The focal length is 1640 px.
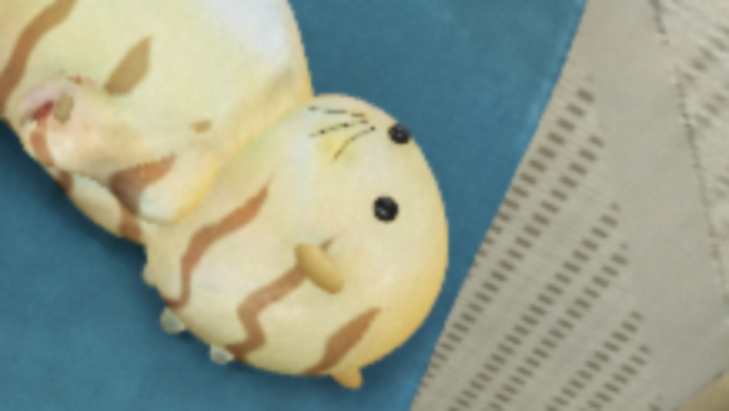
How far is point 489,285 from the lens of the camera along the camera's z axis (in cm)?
117.4

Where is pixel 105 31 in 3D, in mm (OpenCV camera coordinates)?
(-88, -60, 568)

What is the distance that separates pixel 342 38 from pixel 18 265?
7.25 inches

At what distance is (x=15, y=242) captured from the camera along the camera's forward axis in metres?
0.635

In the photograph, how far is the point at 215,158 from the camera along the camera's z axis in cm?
58.1

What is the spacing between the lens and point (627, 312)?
3.759ft

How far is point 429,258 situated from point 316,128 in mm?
63

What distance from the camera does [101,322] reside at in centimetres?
63.2

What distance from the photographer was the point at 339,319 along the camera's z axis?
1.921 ft

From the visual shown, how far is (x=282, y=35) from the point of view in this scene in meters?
0.605

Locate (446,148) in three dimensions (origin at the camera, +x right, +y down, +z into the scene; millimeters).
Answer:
(36, -25, 724)

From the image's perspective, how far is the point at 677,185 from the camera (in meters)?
1.022

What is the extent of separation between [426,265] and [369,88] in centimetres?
14.9
